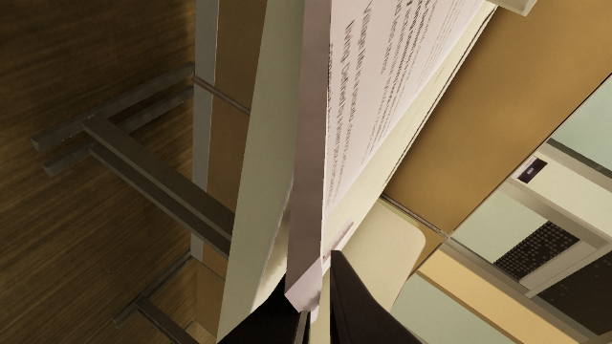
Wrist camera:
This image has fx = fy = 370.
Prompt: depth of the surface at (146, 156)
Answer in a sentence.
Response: Its depth is about 1075 mm.

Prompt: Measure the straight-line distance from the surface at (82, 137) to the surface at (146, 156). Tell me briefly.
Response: About 264 mm, straight-line.

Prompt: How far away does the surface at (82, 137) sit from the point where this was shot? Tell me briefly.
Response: About 1167 mm.

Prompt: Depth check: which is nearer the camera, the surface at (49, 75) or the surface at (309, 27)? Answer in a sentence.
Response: That would be the surface at (309, 27).

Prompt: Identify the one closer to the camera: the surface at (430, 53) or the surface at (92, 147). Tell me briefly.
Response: The surface at (430, 53), I think.

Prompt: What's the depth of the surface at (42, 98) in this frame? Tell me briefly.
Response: 982 mm, roughly.

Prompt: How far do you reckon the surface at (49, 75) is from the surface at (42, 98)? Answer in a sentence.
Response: I'd say 67 mm.

